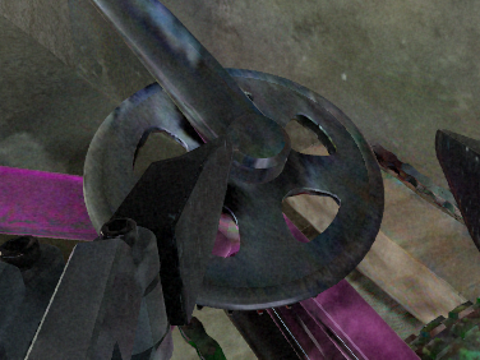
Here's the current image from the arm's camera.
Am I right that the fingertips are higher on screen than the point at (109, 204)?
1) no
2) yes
2) yes
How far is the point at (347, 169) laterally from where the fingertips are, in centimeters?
1.6 cm to the right.
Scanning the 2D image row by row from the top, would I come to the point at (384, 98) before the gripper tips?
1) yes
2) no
1) yes
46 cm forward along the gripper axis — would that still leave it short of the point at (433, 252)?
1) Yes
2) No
2) No
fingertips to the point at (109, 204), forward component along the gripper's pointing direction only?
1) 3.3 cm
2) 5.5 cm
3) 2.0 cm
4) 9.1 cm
2) 5.5 cm
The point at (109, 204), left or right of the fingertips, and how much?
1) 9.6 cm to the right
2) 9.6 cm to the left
2) 9.6 cm to the left
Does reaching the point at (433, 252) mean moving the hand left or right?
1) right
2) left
1) right
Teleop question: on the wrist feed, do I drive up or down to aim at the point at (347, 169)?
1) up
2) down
2) down
